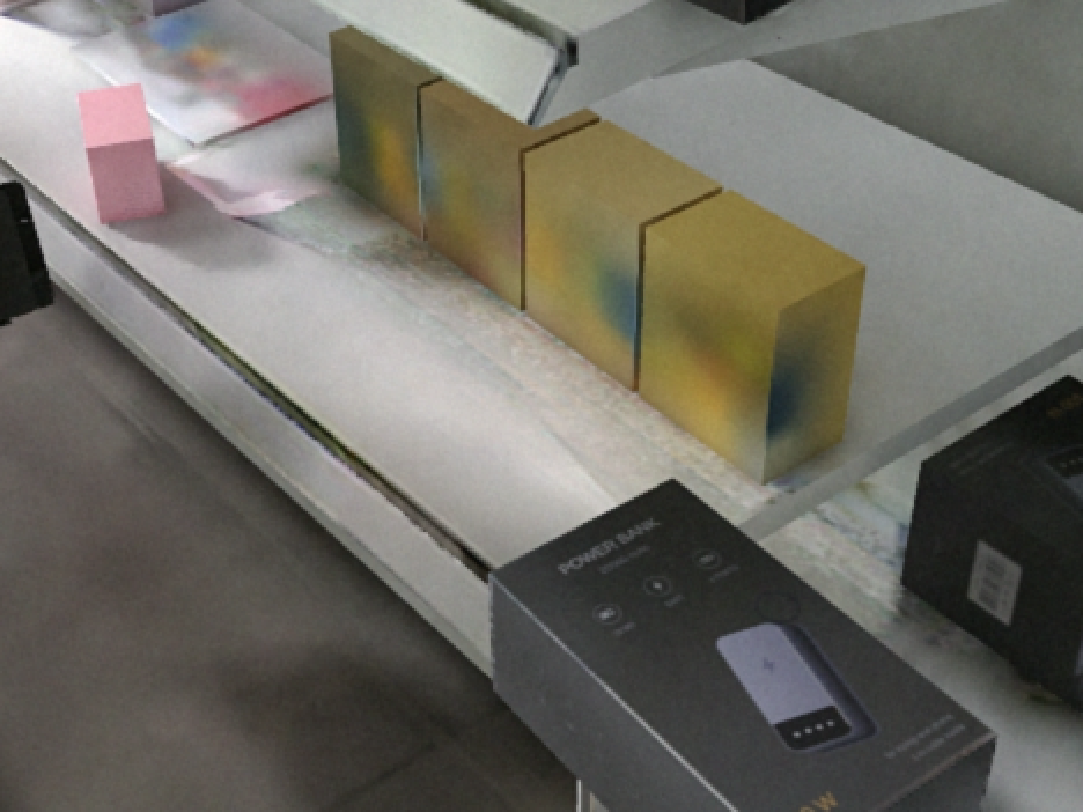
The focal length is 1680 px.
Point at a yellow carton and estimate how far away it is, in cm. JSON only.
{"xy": [776, 327], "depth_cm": 77.4}
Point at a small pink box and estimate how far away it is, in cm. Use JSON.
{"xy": [119, 195], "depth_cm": 105.1}
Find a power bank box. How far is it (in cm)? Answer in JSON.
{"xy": [709, 635], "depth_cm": 65.6}
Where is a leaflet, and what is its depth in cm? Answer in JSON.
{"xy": [237, 63], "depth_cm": 122.0}
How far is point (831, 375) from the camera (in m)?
0.820
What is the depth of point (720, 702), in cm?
62.8
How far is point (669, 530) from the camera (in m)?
0.705
